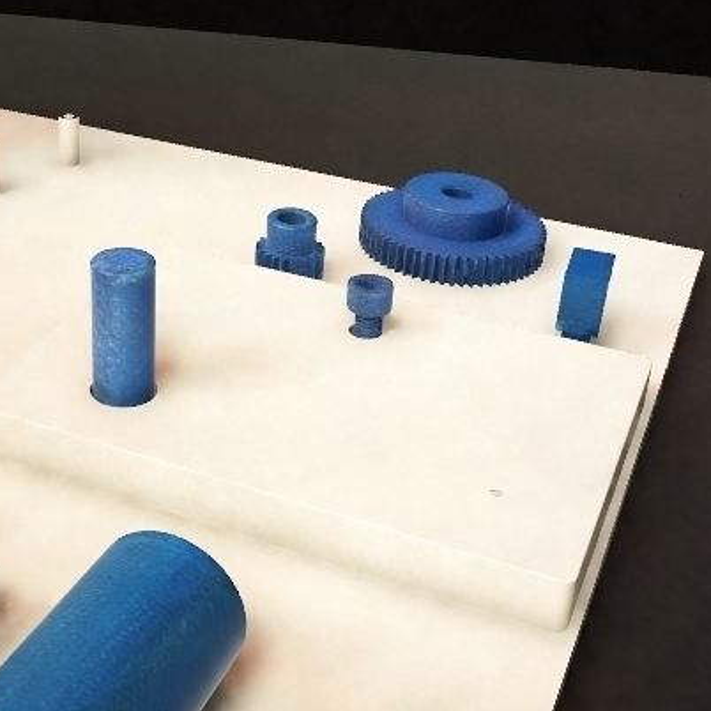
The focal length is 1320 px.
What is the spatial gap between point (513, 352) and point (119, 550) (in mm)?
149

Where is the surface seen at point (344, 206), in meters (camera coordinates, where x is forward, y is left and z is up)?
(0.477, 0.004, 0.054)

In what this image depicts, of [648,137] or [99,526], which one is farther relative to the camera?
[648,137]

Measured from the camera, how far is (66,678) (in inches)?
8.51

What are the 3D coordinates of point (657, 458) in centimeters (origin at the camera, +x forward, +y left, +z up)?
(36.1, -7.9, -2.7)

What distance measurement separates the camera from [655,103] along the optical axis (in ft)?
2.061

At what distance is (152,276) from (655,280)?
0.196m

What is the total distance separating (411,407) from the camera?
0.334 metres

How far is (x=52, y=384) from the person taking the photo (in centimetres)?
32.9

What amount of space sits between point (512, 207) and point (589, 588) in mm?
191

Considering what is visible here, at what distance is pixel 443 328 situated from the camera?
0.372 meters

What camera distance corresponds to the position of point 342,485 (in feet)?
0.992

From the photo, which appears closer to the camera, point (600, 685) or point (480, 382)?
point (600, 685)

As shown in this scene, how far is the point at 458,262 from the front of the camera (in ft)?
1.394

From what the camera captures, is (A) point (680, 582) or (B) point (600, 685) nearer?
(B) point (600, 685)

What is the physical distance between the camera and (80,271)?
41.5 cm

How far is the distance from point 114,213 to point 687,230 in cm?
21.0
